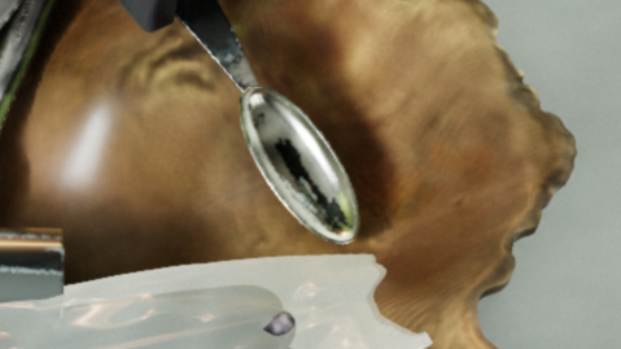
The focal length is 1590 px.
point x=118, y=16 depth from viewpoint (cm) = 38.6
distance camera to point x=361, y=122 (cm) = 38.9
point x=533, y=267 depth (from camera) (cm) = 40.9
